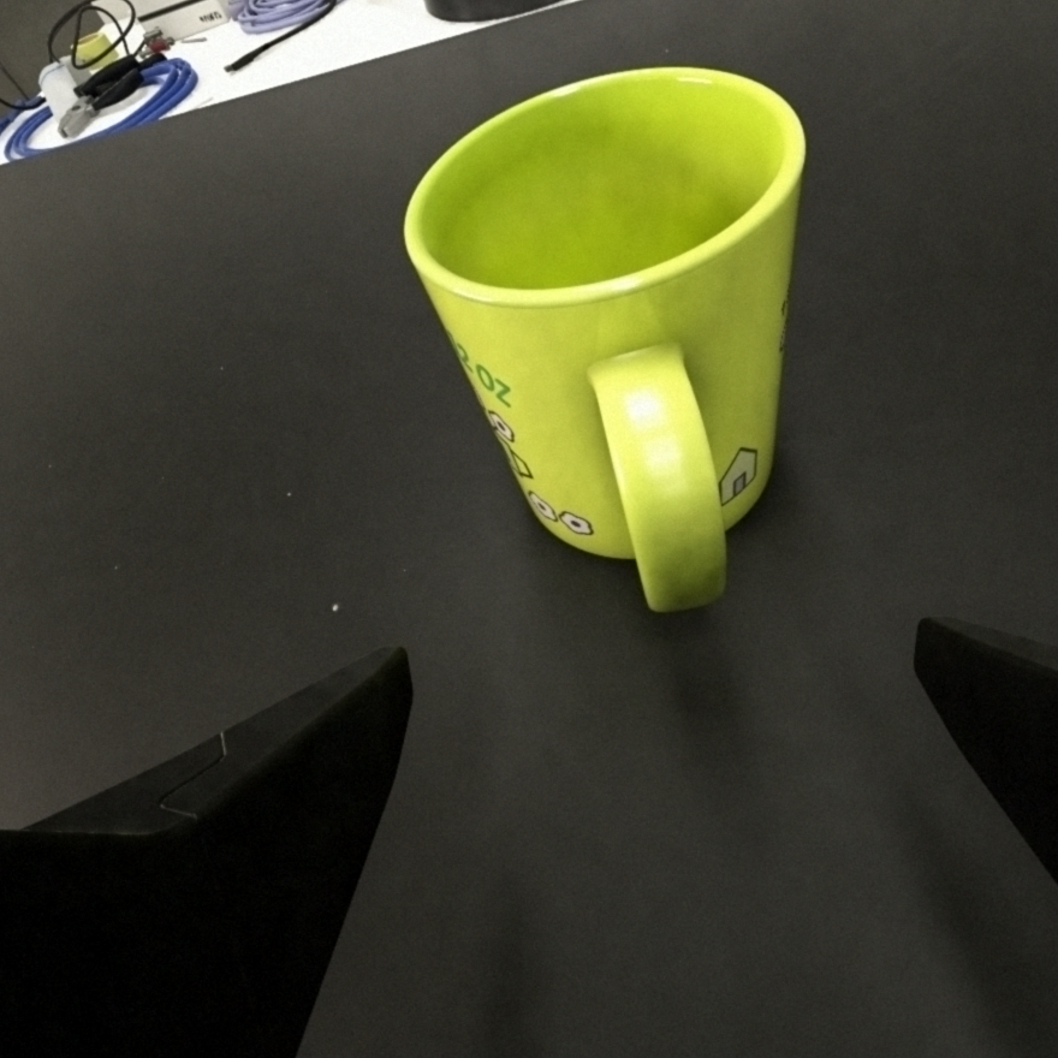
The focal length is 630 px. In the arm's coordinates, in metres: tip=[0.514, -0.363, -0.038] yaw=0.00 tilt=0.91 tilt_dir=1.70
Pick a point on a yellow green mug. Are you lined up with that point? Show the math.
Yellow green mug: at (677, 188)
Where the gripper would land if it went straight down: (683, 751)
Gap right in the picture ≈ 0.021 m
Gap up in the picture ≈ 0.129 m
Picture right, in the arm's axes = (cos(yaw), sin(yaw)) = (cos(0.00), sin(0.00)) = (1.000, 0.000)
Picture up, in the arm's axes = (-sin(yaw), cos(yaw)) = (0.000, 1.000)
Move = gap right * picture right + gap up * picture up = 0.021 * (1.000, 0.000) + 0.129 * (0.000, 1.000) = (0.021, 0.129) m
New position = tip + move = (0.514, -0.363) + (0.021, 0.129) = (0.535, -0.234) m
Length of the move = sqrt(0.021^2 + 0.129^2) = 0.131 m
Lined up (within 0.02 m)? 0.131 >= 0.02, so no
